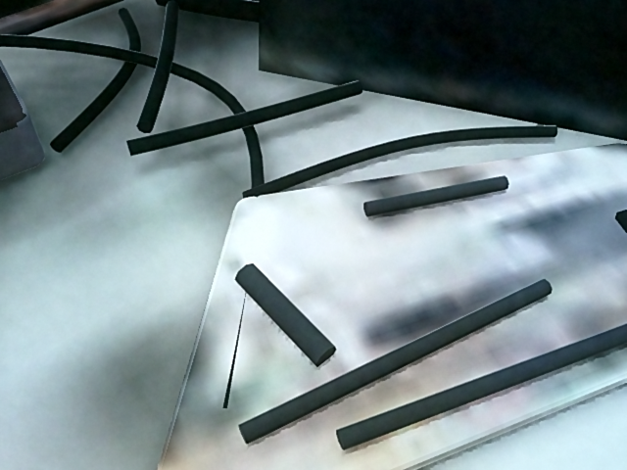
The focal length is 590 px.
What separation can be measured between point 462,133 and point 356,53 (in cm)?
4.1

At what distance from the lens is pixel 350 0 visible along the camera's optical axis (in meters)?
0.167

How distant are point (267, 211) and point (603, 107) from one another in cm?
10.5

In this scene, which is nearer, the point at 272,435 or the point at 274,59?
the point at 272,435

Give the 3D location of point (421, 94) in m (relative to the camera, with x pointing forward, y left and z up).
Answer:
(0.184, -0.034, 0.044)

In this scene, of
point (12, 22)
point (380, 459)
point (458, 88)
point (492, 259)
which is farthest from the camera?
point (12, 22)

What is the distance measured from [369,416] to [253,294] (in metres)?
0.036

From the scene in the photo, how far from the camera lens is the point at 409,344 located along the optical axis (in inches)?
4.83

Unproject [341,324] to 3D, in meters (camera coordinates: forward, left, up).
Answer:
(0.129, -0.006, -0.020)

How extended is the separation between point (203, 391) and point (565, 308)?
0.271 ft

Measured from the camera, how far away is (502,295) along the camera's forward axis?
13.6cm

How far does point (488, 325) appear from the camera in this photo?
0.131m

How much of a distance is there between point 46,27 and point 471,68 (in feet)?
0.472

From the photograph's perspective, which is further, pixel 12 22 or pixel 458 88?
pixel 12 22

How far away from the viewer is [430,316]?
131 mm

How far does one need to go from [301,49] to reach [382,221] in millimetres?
67

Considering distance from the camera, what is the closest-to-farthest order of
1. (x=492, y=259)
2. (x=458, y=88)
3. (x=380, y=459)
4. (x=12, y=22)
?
(x=380, y=459) < (x=492, y=259) < (x=458, y=88) < (x=12, y=22)

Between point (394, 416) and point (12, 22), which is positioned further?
point (12, 22)

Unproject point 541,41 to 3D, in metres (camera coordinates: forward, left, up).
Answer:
(0.163, -0.063, 0.053)

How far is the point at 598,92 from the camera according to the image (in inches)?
6.68

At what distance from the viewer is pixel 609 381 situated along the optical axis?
0.124 meters

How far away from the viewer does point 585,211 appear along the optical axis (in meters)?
0.154

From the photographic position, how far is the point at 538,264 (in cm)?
14.2
